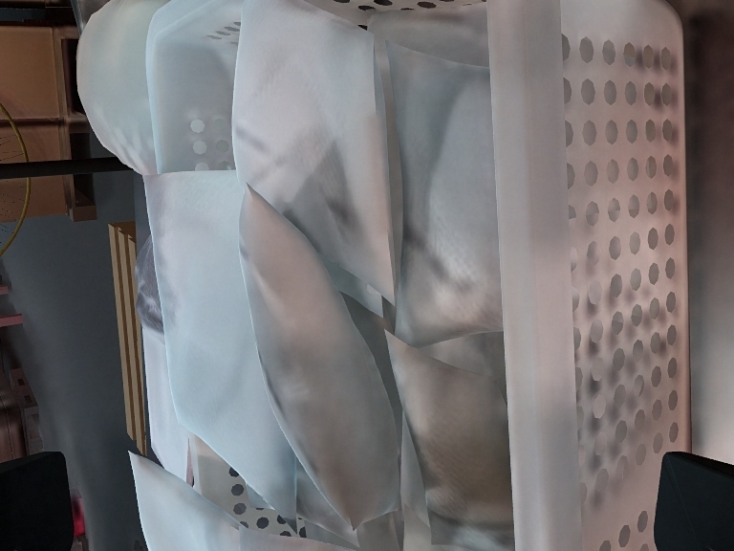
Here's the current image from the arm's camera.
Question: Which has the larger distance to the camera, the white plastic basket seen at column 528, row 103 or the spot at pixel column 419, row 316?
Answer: the spot at pixel column 419, row 316

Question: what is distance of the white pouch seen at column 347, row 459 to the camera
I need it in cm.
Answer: 26.2 cm

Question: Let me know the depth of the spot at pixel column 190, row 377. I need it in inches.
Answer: 14.6 in

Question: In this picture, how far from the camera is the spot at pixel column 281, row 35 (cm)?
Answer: 27.3 cm

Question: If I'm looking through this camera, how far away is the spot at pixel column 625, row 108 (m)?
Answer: 0.238 m

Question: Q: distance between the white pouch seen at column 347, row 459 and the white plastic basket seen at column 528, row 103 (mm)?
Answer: 139 mm

